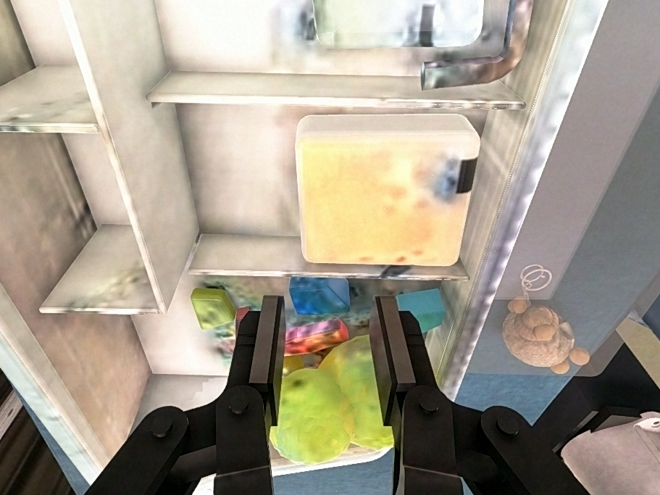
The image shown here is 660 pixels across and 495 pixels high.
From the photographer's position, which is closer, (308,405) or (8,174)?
(8,174)

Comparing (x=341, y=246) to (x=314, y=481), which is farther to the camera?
(x=314, y=481)

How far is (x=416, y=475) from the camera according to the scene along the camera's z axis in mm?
88

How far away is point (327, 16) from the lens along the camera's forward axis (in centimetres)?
9.6

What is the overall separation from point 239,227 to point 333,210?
4.4cm

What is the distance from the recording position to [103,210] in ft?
0.494

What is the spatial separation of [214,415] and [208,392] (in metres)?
0.101

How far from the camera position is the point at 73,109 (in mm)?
93

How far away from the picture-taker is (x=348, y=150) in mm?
117

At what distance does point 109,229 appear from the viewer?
15.2cm

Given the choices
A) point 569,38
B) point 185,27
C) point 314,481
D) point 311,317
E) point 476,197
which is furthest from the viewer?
point 314,481

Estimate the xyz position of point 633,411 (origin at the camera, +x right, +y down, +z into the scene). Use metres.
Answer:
(0.418, 0.226, 0.586)

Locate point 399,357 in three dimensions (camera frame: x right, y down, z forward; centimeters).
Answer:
(2.0, 3.2, 12.0)

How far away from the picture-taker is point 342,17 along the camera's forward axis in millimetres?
96

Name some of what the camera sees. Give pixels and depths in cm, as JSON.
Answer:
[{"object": "pale yellow square block", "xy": [343, 164], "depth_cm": 11.9}, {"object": "small yellow-green block", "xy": [204, 303], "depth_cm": 17.0}]

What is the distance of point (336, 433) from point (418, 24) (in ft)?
0.433

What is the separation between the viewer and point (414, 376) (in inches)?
4.54

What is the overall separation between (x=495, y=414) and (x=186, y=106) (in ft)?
0.406
